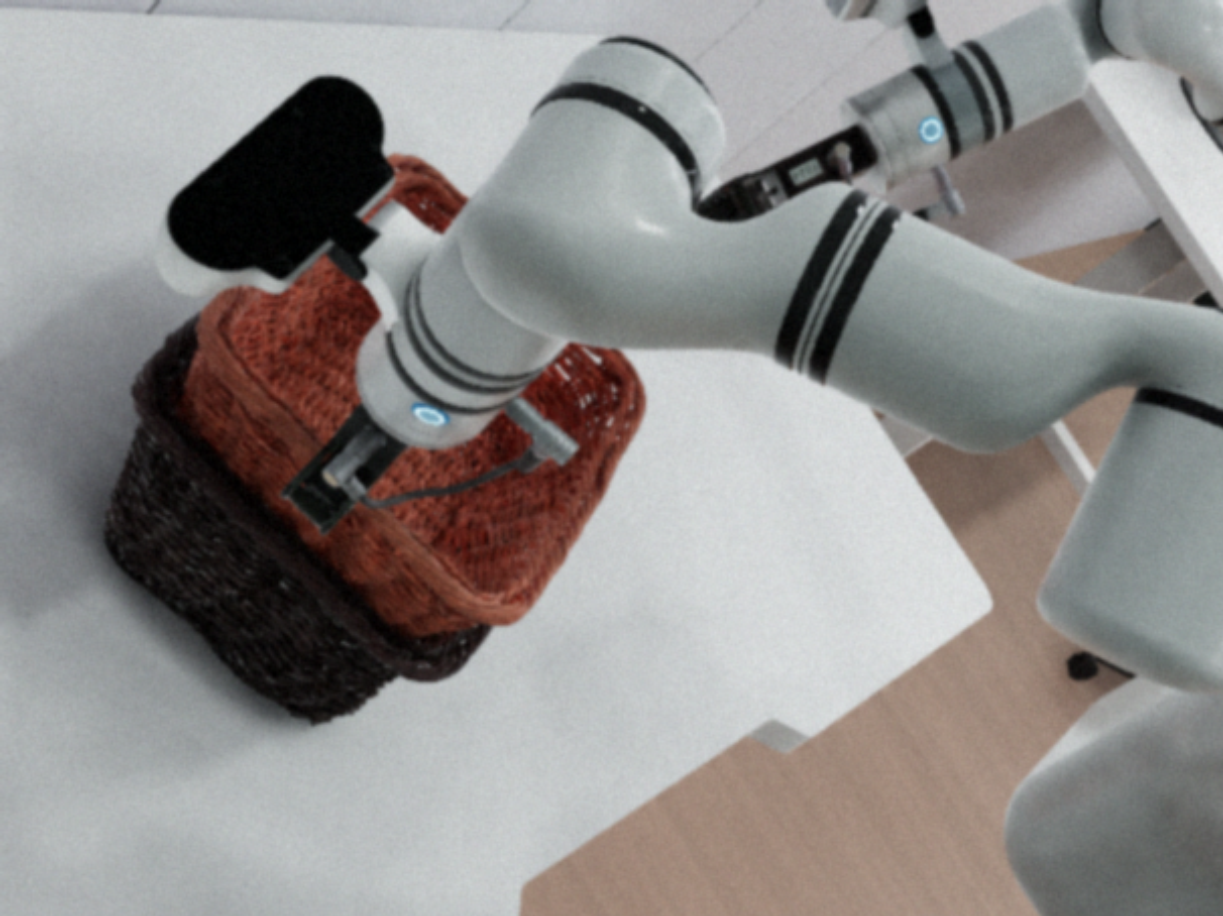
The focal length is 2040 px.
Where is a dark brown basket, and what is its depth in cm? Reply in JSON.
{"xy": [154, 509], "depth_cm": 94.9}
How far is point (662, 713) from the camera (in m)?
1.279
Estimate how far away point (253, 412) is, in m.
0.900
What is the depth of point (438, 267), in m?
0.691
